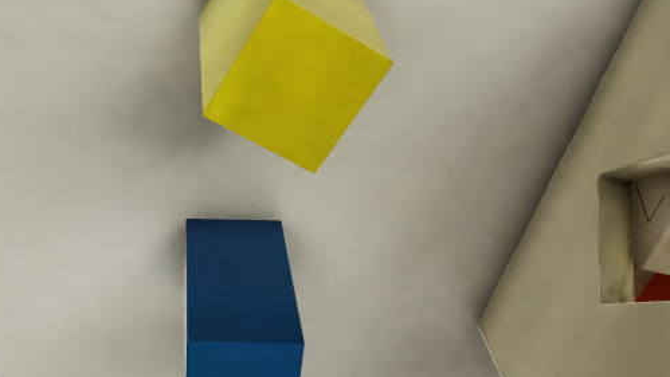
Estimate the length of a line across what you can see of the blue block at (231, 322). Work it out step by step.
True size ~ 3.0 cm
Edge pixels: (184, 322), (300, 322)
Size in the image = 300 - 184 = 116 px
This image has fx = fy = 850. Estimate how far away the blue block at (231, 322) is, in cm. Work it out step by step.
Distance from the camera = focal length * true size / size in the image = 850 * 3.0 / 116 = 22.0 cm
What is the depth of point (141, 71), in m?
0.230
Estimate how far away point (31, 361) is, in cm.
28.4
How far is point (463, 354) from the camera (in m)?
0.292
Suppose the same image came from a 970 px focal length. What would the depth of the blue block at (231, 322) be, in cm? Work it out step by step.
Distance from the camera = focal length * true size / size in the image = 970 * 3.0 / 116 = 25.1 cm
